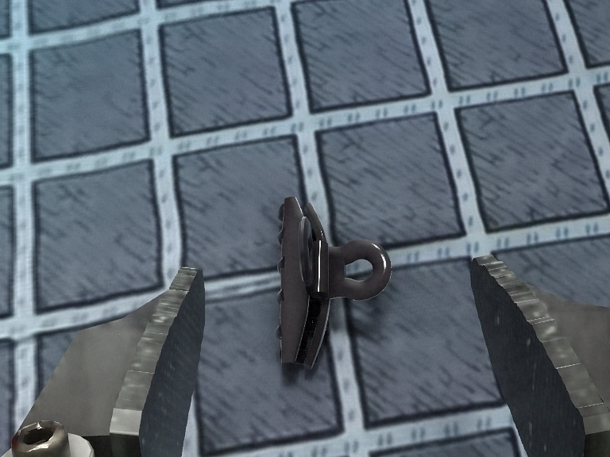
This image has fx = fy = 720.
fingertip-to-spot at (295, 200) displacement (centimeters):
left: 1; up: 0; forward: 4
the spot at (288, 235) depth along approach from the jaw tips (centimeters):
3
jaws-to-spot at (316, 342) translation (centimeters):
left: 0; down: 2; forward: 2
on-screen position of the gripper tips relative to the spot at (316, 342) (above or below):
above
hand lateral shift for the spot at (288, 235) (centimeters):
left: 1
